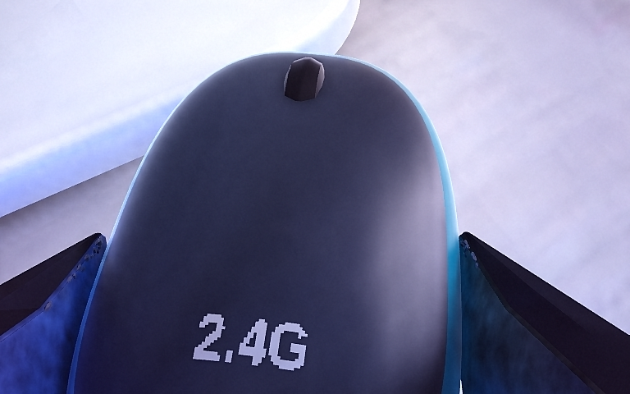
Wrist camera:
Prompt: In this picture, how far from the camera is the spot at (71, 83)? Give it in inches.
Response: The estimated depth of the spot at (71, 83) from the camera is 6.3 inches.

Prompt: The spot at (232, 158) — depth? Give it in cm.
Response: The spot at (232, 158) sits 9.8 centimetres from the camera.

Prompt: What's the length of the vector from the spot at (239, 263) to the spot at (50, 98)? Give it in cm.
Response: The direct distance between the spot at (239, 263) and the spot at (50, 98) works out to 9.3 centimetres.

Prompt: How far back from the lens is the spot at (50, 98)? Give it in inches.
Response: The depth of the spot at (50, 98) is 6.2 inches.

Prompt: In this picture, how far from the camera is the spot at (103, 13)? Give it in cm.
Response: The spot at (103, 13) sits 17.0 centimetres from the camera.

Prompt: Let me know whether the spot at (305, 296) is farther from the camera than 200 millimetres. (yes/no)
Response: no

